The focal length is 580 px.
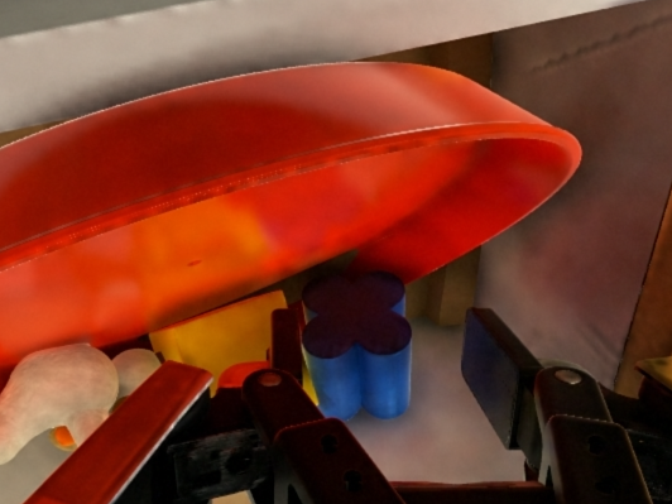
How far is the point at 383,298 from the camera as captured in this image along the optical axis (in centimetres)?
20.3

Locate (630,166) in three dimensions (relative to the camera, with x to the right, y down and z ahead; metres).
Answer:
(0.065, -0.019, 0.133)

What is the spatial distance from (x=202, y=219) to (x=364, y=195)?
48mm

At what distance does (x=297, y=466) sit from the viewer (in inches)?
3.56

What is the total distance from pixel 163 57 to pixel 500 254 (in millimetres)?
152

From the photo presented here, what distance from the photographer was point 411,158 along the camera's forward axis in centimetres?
14.0

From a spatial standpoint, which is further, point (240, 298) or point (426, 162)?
point (240, 298)

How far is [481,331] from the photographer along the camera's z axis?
6.19 inches

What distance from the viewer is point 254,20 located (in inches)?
3.16

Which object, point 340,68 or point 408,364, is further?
point 408,364

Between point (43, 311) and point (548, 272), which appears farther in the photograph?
point (548, 272)

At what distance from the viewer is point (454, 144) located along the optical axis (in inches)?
5.63

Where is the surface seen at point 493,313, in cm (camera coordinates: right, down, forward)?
(4.2, 1.7, 16.3)

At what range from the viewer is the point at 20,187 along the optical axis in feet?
0.21

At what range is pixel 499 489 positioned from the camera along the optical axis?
0.315 ft

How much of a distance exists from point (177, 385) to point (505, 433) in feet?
0.26

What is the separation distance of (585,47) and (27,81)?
119mm

